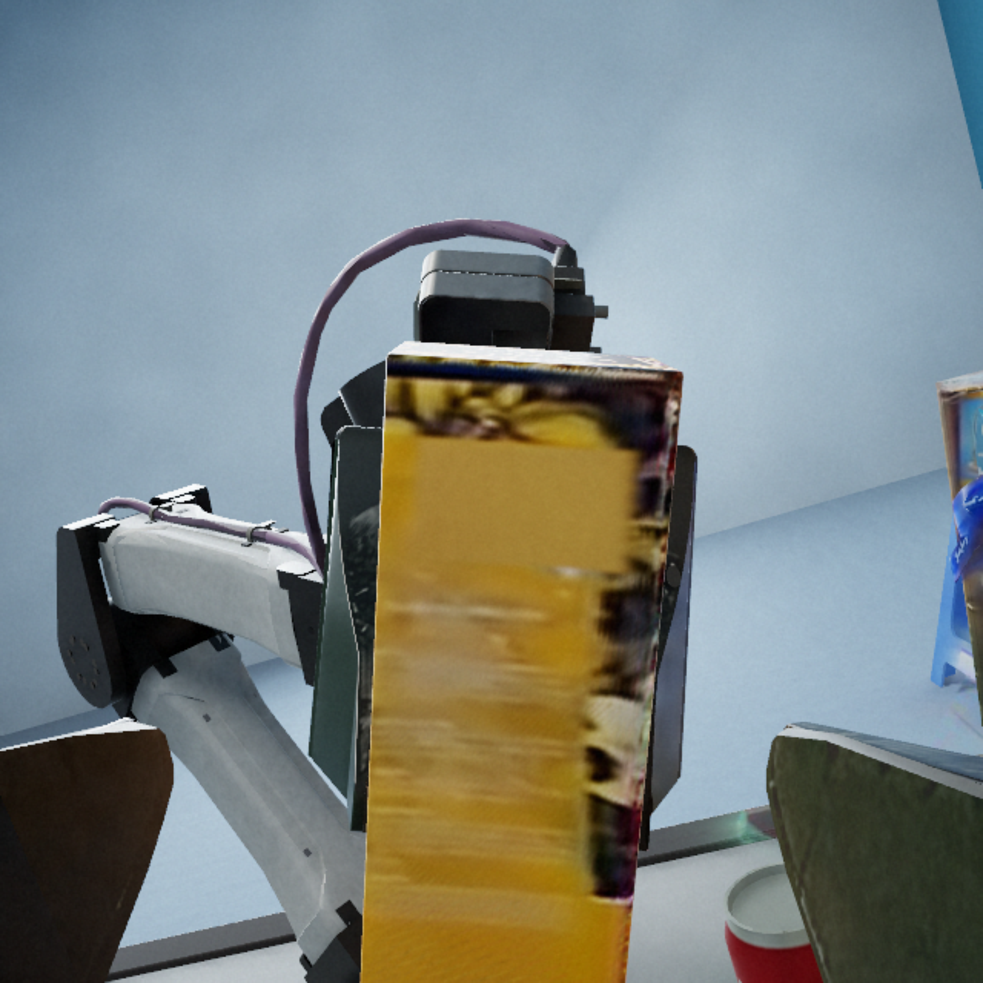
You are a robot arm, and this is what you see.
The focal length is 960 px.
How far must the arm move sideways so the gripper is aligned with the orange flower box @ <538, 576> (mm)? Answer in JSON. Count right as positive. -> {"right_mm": 12}
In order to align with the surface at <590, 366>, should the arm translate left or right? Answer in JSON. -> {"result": "right"}
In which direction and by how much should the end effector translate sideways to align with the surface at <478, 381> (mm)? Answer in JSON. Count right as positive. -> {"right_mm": 2}
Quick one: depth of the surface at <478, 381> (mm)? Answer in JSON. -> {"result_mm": 159}
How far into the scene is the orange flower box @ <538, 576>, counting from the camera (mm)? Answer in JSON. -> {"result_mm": 164}
